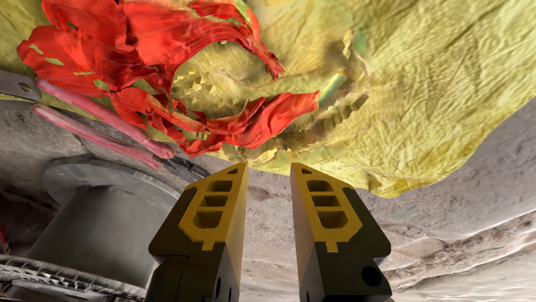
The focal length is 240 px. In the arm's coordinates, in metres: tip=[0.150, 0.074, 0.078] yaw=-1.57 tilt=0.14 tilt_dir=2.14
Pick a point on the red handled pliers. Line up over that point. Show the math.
Red handled pliers: at (160, 152)
Going straight down, the gripper lands at: (279, 98)
Error right in the picture ≈ -0.129 m
Error up in the picture ≈ -0.091 m
Picture right, in the arm's axes = (cos(yaw), sin(yaw)) = (cos(-1.57), sin(-1.57)) = (0.001, -1.000)
Picture up, in the arm's axes = (-sin(yaw), cos(yaw)) = (1.000, 0.001)
Move = error right * picture right + error up * picture up = -0.129 * (0.001, -1.000) + (-0.091) * (1.000, 0.001) = (-0.091, 0.129) m
New position = tip + move = (0.150, 0.074) + (-0.091, 0.129) = (0.059, 0.203) m
Length of the move = sqrt((-0.091)^2 + 0.129^2) = 0.158 m
Lined up before moving (within 0.02 m)? 0.158 >= 0.02, so no
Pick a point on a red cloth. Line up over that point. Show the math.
Red cloth: at (153, 22)
Going straight down, the gripper lands at: (279, 98)
Error right in the picture ≈ -0.073 m
Error up in the picture ≈ 0.057 m
Picture right, in the arm's axes = (cos(yaw), sin(yaw)) = (cos(-1.57), sin(-1.57)) = (0.001, -1.000)
Picture up, in the arm's axes = (-sin(yaw), cos(yaw)) = (1.000, 0.001)
Move = error right * picture right + error up * picture up = -0.073 * (0.001, -1.000) + 0.057 * (1.000, 0.001) = (0.057, 0.073) m
New position = tip + move = (0.150, 0.074) + (0.057, 0.073) = (0.207, 0.147) m
Length of the move = sqrt(0.057^2 + 0.073^2) = 0.093 m
Lined up before moving (within 0.02 m)? 0.093 >= 0.02, so no
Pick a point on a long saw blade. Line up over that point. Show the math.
Long saw blade: at (14, 83)
Going straight down, the gripper lands at: (279, 98)
Error right in the picture ≈ -0.234 m
Error up in the picture ≈ -0.009 m (measured parallel to the ground, though from here the point appears above the landing spot)
Picture right, in the arm's axes = (cos(yaw), sin(yaw)) = (cos(-1.57), sin(-1.57)) = (0.001, -1.000)
Picture up, in the arm's axes = (-sin(yaw), cos(yaw)) = (1.000, 0.001)
Move = error right * picture right + error up * picture up = -0.234 * (0.001, -1.000) + (-0.009) * (1.000, 0.001) = (-0.009, 0.234) m
New position = tip + move = (0.150, 0.074) + (-0.009, 0.234) = (0.141, 0.308) m
Length of the move = sqrt((-0.009)^2 + 0.234^2) = 0.234 m
Lined up before moving (within 0.02 m)? 0.234 >= 0.02, so no
